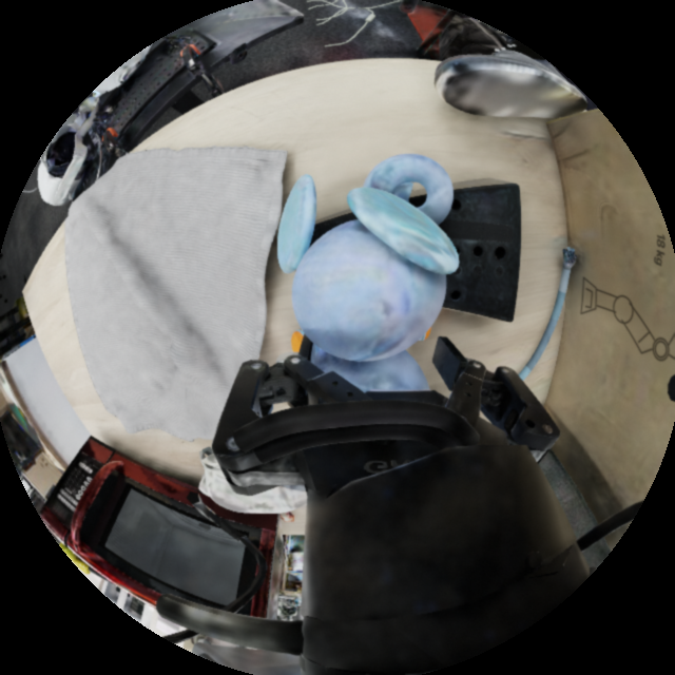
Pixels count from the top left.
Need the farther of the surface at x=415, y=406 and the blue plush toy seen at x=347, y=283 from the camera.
The blue plush toy seen at x=347, y=283
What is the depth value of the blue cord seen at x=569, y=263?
0.19 m
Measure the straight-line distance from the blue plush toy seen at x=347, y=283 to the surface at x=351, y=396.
0.05 m
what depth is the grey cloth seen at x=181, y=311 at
0.23 m
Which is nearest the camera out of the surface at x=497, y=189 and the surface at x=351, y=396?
The surface at x=351, y=396
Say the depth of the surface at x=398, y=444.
0.07 m
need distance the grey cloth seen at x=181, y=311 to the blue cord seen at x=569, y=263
0.47 m
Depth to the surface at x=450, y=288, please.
0.19 m
